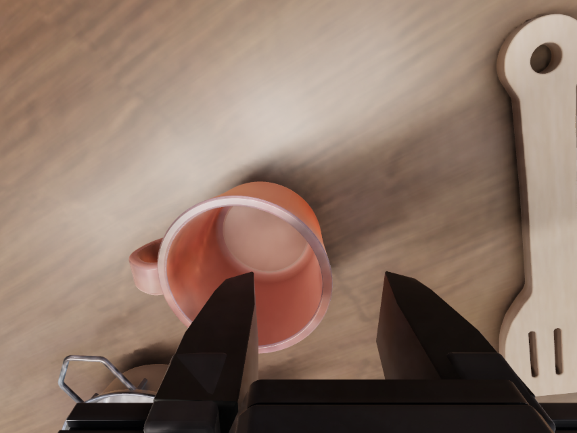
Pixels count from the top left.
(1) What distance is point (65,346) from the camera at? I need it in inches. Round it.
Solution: 8 in
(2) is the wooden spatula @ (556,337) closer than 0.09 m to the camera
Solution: no
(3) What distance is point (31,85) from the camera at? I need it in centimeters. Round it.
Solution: 15 cm
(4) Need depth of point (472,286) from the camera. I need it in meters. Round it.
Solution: 0.16 m
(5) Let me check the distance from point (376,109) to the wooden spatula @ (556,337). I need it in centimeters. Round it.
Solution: 12 cm
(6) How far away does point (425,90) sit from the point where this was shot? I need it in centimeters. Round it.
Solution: 13 cm
